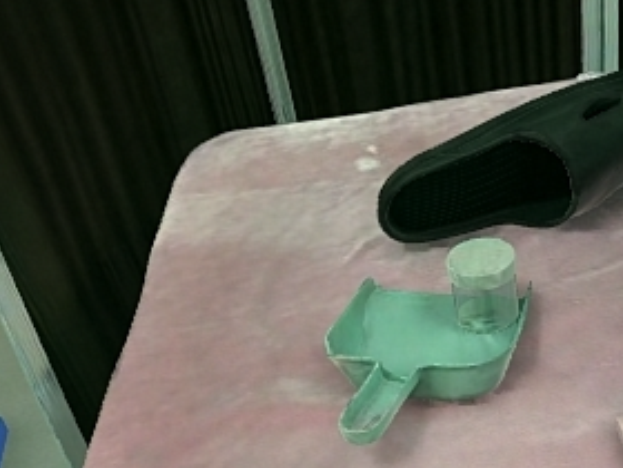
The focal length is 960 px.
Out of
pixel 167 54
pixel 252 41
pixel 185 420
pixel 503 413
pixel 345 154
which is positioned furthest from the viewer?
pixel 252 41

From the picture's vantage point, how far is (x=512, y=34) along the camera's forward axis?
1285 millimetres

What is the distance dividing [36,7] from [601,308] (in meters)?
0.817

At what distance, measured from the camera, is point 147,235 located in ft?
4.472

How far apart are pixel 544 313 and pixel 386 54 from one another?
0.745 meters

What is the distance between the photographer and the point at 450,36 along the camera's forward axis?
131.4 cm

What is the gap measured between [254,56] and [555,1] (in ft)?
1.383

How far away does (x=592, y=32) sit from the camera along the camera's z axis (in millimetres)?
1263

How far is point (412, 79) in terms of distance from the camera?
1.366 meters

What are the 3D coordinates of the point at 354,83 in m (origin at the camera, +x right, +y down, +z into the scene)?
(0.064, -0.215, 1.401)

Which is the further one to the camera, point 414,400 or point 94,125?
point 94,125

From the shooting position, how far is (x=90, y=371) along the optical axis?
1459 mm

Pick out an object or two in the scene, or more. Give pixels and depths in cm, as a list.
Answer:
- black slipper (463, 192): 77.5 cm
- small round jar (503, 301): 66.2 cm
- green dustpan (439, 355): 66.5 cm

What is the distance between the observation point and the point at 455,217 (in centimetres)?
79.2

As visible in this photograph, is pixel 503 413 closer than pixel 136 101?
Yes

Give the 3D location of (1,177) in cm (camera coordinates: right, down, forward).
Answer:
(-39.7, -7.2, 130.6)

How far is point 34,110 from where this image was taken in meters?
1.268

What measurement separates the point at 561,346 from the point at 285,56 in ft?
2.805
